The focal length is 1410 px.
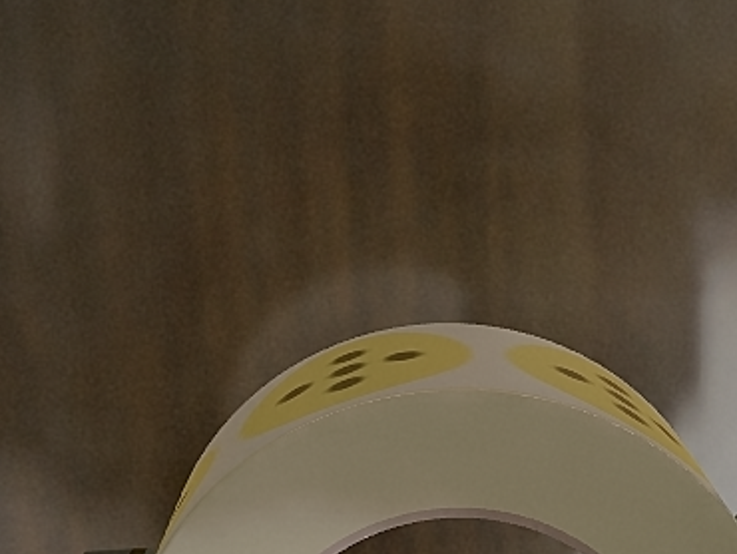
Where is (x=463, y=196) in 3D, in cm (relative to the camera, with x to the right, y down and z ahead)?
(1.1, -1.0, 17.1)

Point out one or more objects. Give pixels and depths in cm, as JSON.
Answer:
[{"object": "white tape roll", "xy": [602, 483], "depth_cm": 12.6}]

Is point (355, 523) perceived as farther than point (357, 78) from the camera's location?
No

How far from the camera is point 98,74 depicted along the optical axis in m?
0.168

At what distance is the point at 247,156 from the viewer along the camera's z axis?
17.0cm

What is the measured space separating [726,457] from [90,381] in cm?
8.0

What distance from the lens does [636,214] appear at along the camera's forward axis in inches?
6.77

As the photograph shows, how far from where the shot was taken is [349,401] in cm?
12.6

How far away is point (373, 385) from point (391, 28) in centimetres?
5.5

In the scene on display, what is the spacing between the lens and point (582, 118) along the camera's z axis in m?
0.170

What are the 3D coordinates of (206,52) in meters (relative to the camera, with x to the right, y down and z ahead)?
(-0.019, -0.026, 0.168)

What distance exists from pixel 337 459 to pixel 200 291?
53mm

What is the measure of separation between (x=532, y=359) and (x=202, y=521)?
36 millimetres

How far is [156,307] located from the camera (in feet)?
0.569

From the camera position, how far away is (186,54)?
0.168 metres

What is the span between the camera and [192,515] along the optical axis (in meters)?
0.127
